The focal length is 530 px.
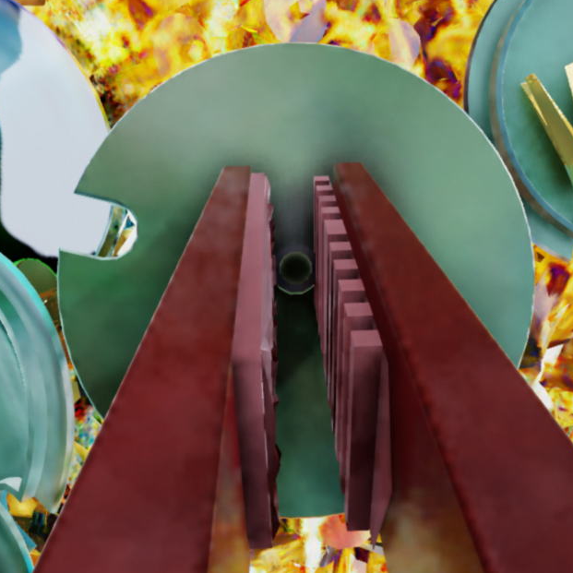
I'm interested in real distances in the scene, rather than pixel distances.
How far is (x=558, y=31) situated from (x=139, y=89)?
4.01 inches

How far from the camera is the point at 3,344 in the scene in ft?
0.35

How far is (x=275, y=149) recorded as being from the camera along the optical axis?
86mm

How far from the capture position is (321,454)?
0.08 metres

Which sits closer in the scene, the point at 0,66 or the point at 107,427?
the point at 107,427

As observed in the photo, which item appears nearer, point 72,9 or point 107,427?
point 107,427

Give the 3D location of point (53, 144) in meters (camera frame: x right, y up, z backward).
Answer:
(-0.049, 0.030, -0.112)

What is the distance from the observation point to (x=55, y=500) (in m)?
0.10

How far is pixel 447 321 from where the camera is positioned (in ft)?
0.12

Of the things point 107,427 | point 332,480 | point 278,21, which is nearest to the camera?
point 107,427

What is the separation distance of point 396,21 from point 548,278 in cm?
7.5

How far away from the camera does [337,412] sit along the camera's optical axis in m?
0.05

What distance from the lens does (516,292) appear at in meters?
0.09

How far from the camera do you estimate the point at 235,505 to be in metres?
0.04

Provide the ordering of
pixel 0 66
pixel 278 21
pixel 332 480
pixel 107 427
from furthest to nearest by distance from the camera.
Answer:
pixel 278 21 → pixel 0 66 → pixel 332 480 → pixel 107 427

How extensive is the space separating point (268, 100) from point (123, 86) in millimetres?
70

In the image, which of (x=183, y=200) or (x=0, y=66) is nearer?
(x=183, y=200)

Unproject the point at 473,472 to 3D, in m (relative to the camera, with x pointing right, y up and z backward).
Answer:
(0.009, -0.009, -0.026)

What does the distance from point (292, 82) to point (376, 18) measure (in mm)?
62

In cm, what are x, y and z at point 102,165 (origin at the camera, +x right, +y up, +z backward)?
(-3.0, 2.0, -8.7)

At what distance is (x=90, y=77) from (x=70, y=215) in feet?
0.16

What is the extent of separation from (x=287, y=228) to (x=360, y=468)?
0.157 ft

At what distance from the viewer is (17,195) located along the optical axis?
0.371 ft
